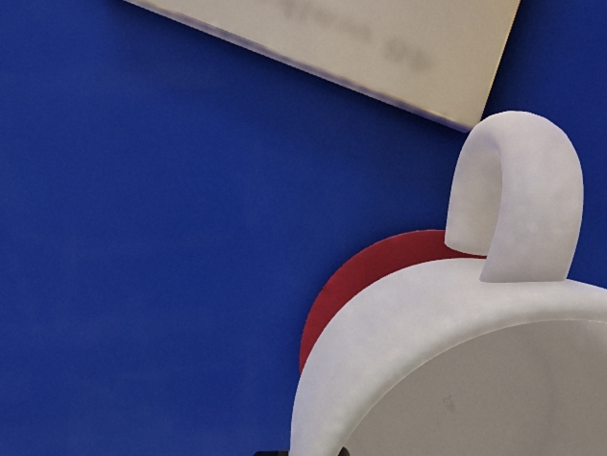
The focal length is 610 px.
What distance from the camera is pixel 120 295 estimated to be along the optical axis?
0.209m

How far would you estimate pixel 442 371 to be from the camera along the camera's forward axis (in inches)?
6.96

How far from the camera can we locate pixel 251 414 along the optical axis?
0.689ft

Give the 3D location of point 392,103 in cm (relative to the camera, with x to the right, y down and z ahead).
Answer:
(2.9, -4.1, 19.8)

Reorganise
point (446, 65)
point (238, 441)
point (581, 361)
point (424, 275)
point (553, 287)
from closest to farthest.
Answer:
point (553, 287) → point (424, 275) → point (581, 361) → point (446, 65) → point (238, 441)

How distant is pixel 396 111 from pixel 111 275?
0.364ft

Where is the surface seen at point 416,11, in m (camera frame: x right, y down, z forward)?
(0.035, -0.068, 0.188)

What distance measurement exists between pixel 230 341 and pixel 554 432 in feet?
0.347

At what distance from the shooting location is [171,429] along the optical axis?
8.30 inches

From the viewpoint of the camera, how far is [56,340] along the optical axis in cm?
21.0

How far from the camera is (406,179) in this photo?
0.204 m

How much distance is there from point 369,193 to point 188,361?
84 millimetres

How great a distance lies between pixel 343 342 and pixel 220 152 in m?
0.102

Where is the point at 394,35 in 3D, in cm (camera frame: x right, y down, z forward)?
(2.8, -6.0, 18.9)

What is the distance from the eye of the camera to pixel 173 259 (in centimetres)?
20.8

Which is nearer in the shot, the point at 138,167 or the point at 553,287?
the point at 553,287

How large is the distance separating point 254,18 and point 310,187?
0.056 meters

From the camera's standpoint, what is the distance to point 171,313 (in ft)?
0.685

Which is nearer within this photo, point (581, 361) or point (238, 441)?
point (581, 361)

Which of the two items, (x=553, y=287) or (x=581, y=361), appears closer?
(x=553, y=287)

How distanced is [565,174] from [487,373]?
0.088 meters

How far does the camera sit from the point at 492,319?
0.091 m

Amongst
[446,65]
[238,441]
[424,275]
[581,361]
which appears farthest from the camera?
[238,441]
